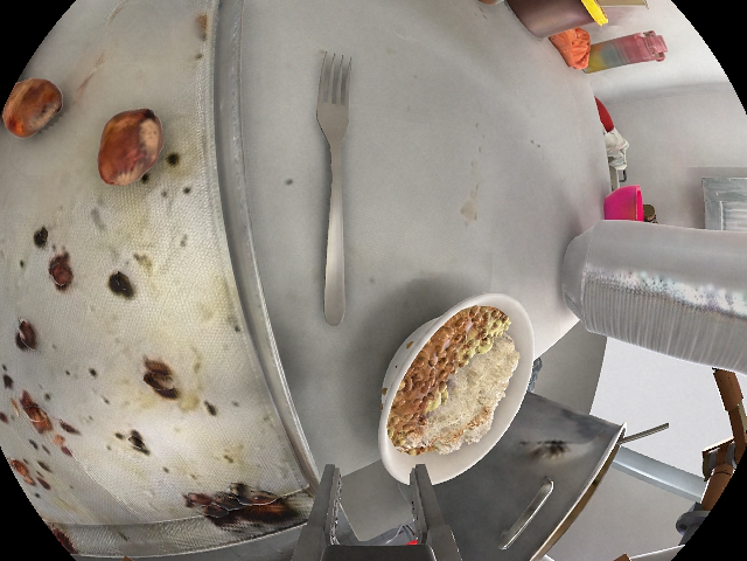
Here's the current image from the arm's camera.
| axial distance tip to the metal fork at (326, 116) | 86 mm |
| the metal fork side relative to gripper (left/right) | Left |
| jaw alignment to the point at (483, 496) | Right by 146 mm; down by 214 mm |
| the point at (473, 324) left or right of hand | Right |
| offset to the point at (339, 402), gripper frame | Left by 28 mm; down by 15 mm; forward by 92 mm |
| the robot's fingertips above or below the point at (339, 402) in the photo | Below |
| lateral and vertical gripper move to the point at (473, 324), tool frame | Right by 79 mm; up by 43 mm |
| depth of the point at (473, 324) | 213 mm |
